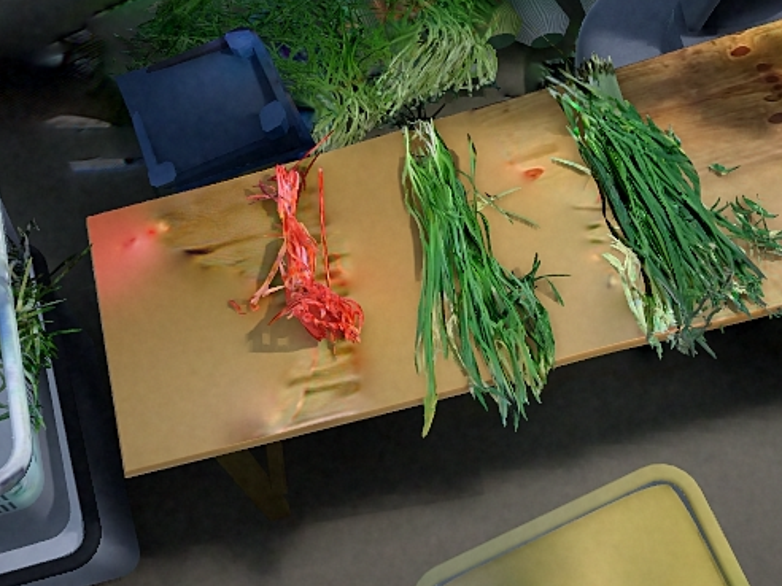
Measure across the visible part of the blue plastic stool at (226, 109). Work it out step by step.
Actual size ~ 31.0 cm
Endpoints: (139, 145), (286, 86)
Size in pixels = sqrt((286 - 139)**2 + (145 - 86)**2) = 158 px
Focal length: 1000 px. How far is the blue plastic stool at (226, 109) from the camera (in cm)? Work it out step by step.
Distance = focal length * actual size / size in pixels = 1000 * 31.0 / 158 = 196.2 cm
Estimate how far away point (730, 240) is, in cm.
136.6
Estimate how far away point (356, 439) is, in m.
2.019
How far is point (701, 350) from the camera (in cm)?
195.0
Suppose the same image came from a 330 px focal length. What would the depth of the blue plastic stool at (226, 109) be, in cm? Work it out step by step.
Distance = focal length * actual size / size in pixels = 330 * 31.0 / 158 = 64.7 cm
